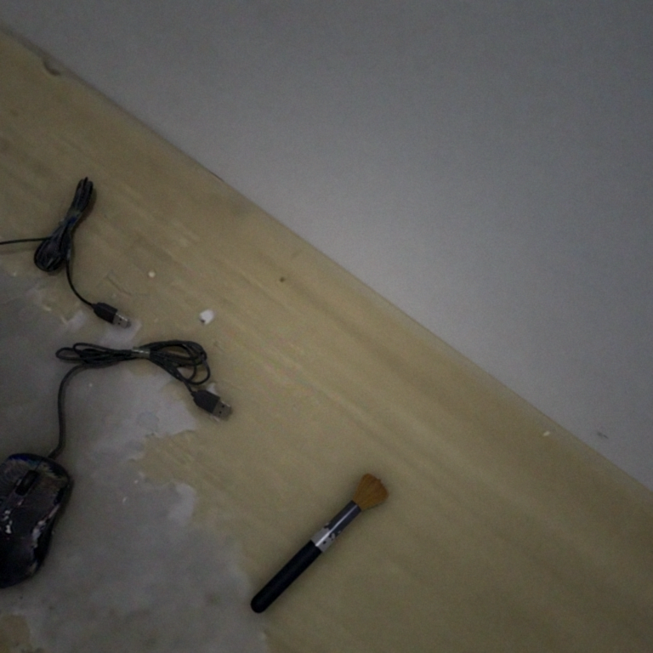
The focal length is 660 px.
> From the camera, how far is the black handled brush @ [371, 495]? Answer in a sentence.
The black handled brush @ [371, 495] has a depth from the camera of 53.1 cm.
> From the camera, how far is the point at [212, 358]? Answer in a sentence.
The point at [212, 358] has a depth from the camera of 57.1 cm.
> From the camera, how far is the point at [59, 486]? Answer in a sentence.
The point at [59, 486] has a depth from the camera of 50.2 cm.
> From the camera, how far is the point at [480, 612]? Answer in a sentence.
The point at [480, 612] has a depth from the camera of 53.4 cm.
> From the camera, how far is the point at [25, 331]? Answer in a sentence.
The point at [25, 331] has a depth from the camera of 55.8 cm.
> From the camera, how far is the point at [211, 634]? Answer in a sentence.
The point at [211, 634] has a depth from the camera of 50.5 cm.
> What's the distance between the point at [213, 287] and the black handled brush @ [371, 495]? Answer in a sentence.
The distance from the point at [213, 287] to the black handled brush @ [371, 495] is 22.8 cm.
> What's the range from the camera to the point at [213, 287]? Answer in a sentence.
The z-distance from the camera to the point at [213, 287] is 59.1 cm.
